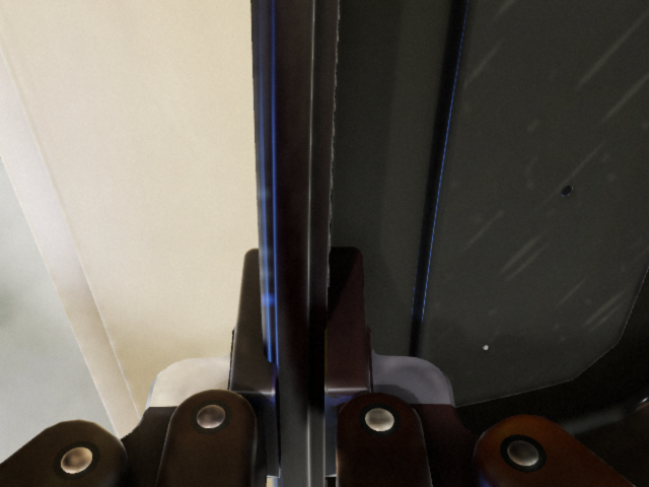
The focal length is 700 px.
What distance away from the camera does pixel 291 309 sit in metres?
0.10

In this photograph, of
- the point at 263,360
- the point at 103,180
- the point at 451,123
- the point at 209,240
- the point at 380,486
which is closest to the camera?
the point at 380,486

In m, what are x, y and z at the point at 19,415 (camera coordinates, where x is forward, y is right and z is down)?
(0.522, -0.227, 0.128)

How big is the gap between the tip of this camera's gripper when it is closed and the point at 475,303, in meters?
0.05

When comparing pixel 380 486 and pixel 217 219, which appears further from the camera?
pixel 217 219

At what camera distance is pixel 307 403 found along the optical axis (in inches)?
4.54

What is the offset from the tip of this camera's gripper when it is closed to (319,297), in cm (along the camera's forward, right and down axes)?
(-3.1, 0.3, 0.0)

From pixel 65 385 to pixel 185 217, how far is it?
363 mm

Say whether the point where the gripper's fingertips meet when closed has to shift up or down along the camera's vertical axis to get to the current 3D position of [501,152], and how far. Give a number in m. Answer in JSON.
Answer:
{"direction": "up", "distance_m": 0.027}

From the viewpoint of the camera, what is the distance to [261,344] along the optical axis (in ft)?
0.36

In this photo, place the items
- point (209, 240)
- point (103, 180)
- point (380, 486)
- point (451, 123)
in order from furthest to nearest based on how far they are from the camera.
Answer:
point (209, 240), point (103, 180), point (451, 123), point (380, 486)

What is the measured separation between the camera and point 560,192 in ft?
0.51

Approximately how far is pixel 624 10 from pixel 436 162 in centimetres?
4.5

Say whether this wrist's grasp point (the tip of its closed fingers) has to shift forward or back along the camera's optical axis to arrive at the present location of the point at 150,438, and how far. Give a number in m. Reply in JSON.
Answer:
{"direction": "back", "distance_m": 0.039}

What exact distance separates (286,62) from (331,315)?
0.05 meters

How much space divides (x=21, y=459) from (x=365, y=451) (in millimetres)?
44

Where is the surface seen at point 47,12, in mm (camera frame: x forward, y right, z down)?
(191, -76, -63)

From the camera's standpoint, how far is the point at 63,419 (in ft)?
1.69

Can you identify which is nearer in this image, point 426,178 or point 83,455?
point 83,455

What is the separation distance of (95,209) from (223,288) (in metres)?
0.06

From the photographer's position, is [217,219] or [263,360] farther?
[217,219]

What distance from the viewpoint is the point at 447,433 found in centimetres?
9.9

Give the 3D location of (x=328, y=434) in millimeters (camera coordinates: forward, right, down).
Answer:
(108, 1, 29)

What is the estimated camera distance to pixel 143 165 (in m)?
0.22

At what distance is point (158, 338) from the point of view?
0.26m

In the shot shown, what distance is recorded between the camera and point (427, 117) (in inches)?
5.39

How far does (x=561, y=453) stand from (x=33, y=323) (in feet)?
1.93
